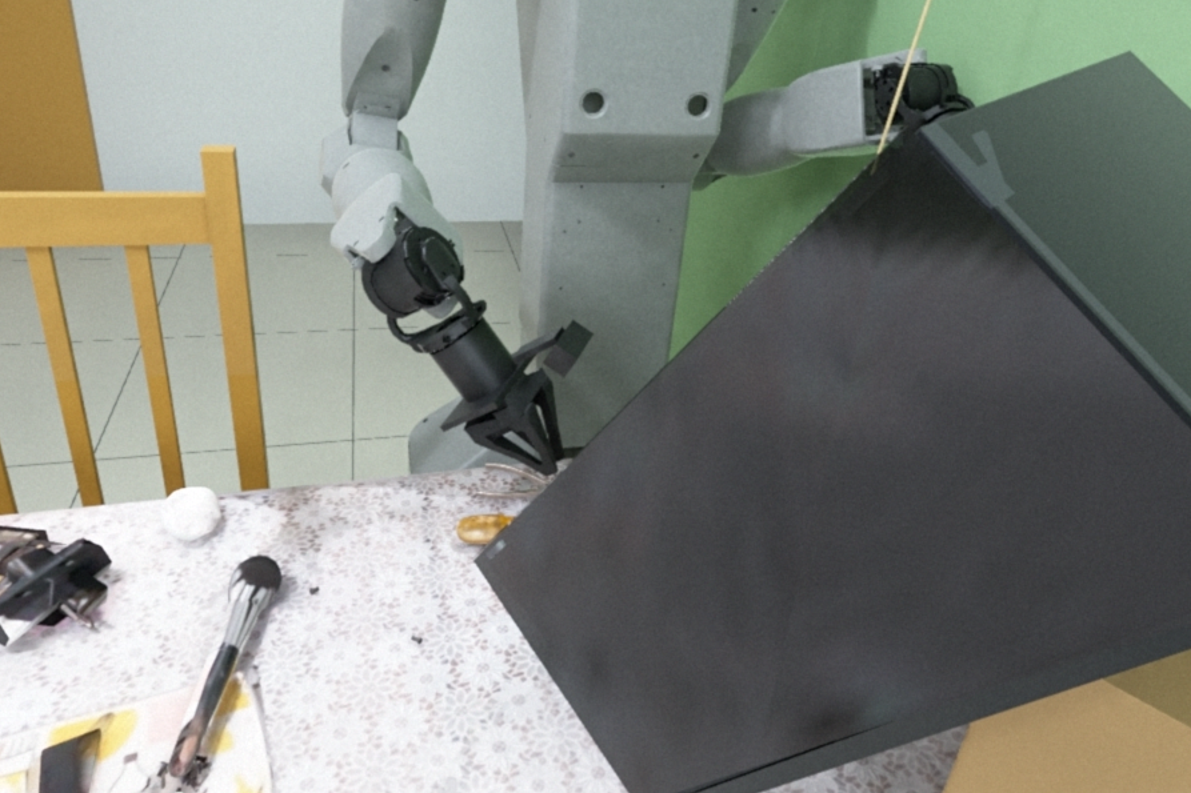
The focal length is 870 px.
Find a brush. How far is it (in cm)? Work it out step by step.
Position in the image: (250, 576)
Edge pixels: (173, 747), (267, 557)
Apparent size = sqrt((267 - 173)**2 + (747 - 557)**2) = 212 px
Actual size ~ 14.9 cm
Distance = focal length * actual size / apparent size = 870 * 14.9 / 212 = 61.1 cm
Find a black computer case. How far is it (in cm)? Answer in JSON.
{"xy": [1062, 263], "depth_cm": 31.7}
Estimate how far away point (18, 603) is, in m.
0.610
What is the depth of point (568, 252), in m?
1.064
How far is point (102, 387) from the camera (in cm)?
219.0
